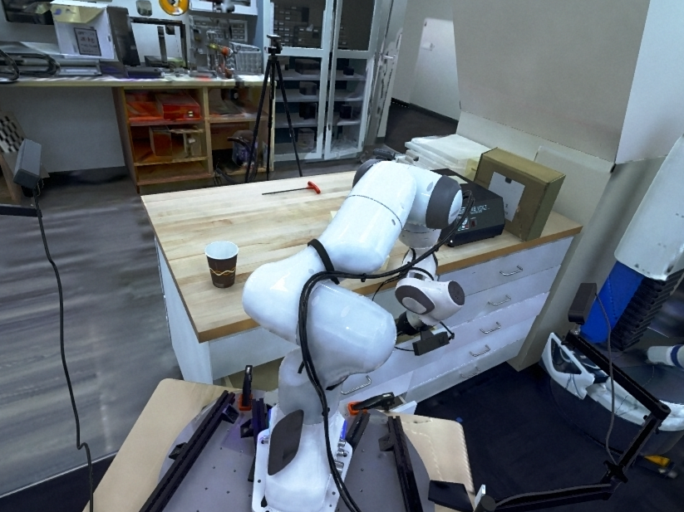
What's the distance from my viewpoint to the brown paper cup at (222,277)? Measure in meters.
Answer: 1.12
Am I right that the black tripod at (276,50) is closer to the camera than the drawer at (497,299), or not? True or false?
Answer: False.
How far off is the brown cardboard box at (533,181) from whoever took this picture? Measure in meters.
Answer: 1.49
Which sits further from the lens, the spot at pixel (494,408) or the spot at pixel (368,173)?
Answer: spot at pixel (494,408)
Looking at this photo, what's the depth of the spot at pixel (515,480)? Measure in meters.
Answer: 1.70
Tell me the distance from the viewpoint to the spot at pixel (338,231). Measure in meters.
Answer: 0.65
